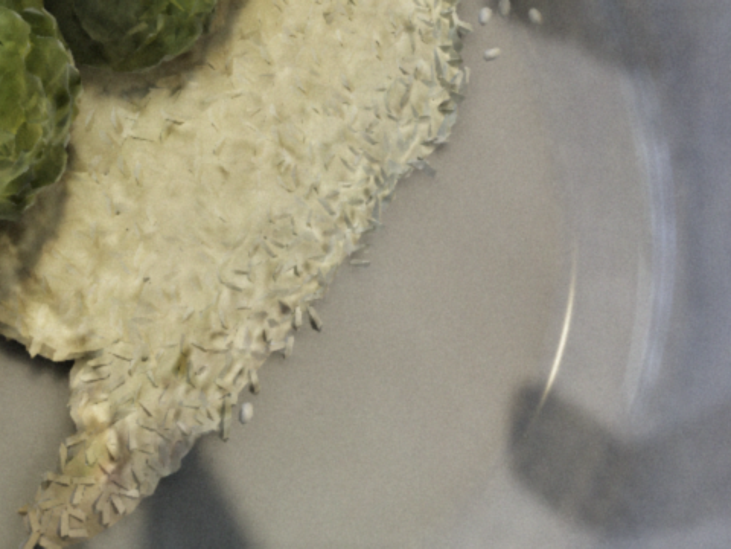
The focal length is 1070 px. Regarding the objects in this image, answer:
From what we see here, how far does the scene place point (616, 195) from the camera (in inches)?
8.73

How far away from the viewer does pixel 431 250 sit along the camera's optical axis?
210 millimetres

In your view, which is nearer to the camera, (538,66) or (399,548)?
(399,548)

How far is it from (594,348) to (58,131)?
113 millimetres

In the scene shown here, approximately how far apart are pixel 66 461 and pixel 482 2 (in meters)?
0.125

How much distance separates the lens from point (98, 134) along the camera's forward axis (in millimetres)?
178

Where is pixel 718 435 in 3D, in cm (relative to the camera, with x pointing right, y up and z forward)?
(6.1, -2.8, 18.5)

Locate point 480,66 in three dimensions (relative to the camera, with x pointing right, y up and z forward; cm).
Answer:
(2.4, 4.3, 22.2)

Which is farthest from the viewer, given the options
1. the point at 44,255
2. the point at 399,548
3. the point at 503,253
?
the point at 503,253

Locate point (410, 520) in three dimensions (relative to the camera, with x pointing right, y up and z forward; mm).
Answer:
(8, -45, 196)

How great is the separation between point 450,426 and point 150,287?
63 millimetres

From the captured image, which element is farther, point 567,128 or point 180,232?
point 567,128

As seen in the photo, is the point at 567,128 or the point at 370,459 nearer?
the point at 370,459

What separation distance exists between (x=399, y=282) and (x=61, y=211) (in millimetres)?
65

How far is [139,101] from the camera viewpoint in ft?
0.594

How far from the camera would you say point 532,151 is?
223 millimetres

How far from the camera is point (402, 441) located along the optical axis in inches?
7.82

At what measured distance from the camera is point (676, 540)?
17.4cm

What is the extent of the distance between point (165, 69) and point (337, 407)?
6.7 centimetres

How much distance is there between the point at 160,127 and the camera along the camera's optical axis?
18.3 centimetres

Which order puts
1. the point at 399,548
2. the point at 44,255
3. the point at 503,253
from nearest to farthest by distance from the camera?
the point at 44,255, the point at 399,548, the point at 503,253

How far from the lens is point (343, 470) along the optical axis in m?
0.193
